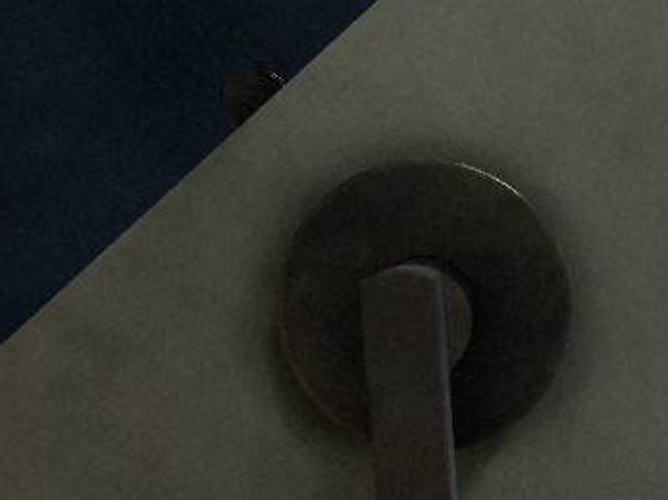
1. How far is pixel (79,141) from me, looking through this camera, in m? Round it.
1.06
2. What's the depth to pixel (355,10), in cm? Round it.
89
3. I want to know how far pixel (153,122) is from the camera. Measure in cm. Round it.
100
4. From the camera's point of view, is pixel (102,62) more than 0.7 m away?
Yep.
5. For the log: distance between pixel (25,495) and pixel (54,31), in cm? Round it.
114
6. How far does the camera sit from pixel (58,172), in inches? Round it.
42
